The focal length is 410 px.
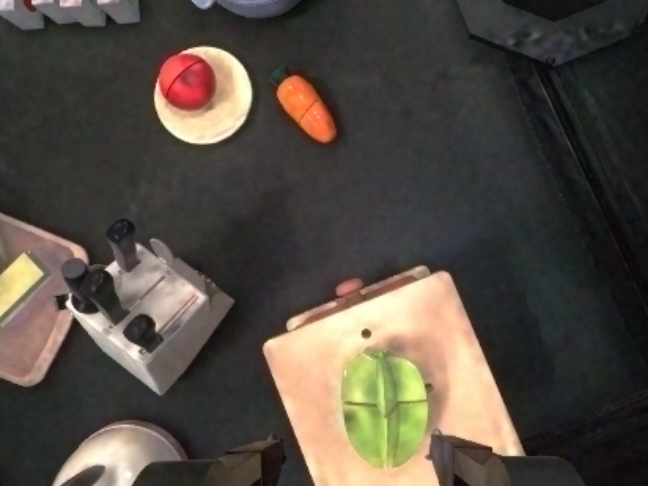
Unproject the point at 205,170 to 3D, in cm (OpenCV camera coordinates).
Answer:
(-11.9, -7.5, 42.2)

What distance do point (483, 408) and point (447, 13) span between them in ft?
1.21

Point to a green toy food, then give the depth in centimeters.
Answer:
(370, 367), 26.1 centimeters

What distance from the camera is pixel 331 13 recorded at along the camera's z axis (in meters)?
0.41

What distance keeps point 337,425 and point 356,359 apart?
6.8cm

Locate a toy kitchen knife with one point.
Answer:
(103,283)

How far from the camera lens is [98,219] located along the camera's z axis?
0.43m

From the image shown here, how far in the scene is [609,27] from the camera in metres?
0.35

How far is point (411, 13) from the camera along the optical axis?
15.73 inches

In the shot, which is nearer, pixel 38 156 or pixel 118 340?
pixel 118 340

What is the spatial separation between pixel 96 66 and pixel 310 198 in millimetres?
264

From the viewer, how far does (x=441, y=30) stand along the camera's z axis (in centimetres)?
39.6

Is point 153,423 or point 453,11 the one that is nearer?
point 453,11

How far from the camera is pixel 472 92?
0.39m

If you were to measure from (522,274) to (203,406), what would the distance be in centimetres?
34.4

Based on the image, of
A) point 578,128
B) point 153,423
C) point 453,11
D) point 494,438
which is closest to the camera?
point 494,438

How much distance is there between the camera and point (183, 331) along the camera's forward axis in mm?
312

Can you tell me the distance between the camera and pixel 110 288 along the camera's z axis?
26.0 centimetres

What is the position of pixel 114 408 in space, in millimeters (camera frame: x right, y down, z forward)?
(-208, 165, 431)
